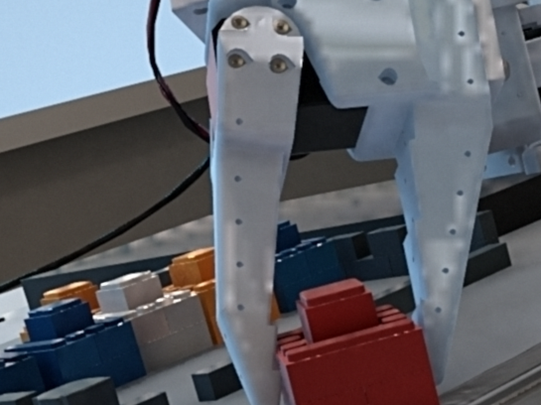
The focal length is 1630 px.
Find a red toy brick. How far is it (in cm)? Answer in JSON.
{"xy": [360, 368], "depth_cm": 36.4}
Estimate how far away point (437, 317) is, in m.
0.388
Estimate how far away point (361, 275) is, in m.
0.625
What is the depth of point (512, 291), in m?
0.512
